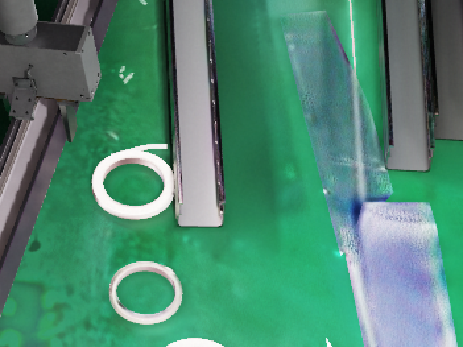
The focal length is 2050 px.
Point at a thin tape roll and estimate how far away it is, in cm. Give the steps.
Position in the image: (165, 313)
Endpoints: (109, 292), (182, 292)
Apparent size = 182 - 109 = 73 px
Real size: about 8.6 cm
Depth = focal length * real size / apparent size = 2050 * 8.6 / 73 = 241.5 cm
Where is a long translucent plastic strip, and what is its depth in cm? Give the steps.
Position in the image: (319, 53)
Endpoints: (308, 135), (372, 118)
Apparent size = sqrt((372 - 308)^2 + (135 - 118)^2) = 66 px
Real size: about 8.9 cm
Depth = focal length * real size / apparent size = 2050 * 8.9 / 66 = 276.4 cm
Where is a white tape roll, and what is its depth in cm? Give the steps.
Position in the image: (160, 166)
Endpoints: (93, 194), (173, 174)
Apparent size = sqrt((173 - 93)^2 + (194 - 174)^2) = 82 px
Real size: about 10.5 cm
Depth = focal length * real size / apparent size = 2050 * 10.5 / 82 = 262.5 cm
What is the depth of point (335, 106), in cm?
263.9
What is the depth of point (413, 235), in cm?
251.0
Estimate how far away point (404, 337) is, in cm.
241.4
